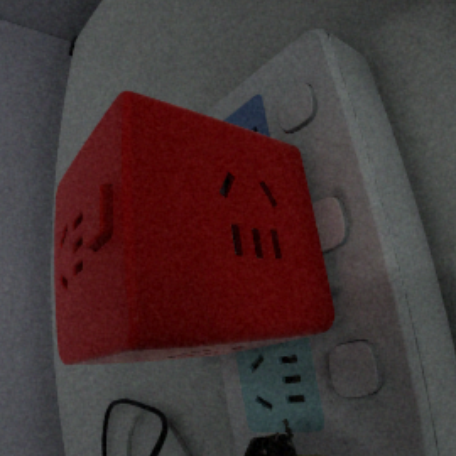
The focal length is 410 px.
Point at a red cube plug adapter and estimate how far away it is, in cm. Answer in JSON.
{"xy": [159, 179], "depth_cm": 8.4}
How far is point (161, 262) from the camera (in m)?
0.077
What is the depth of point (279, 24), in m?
0.190
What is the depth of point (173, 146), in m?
0.090
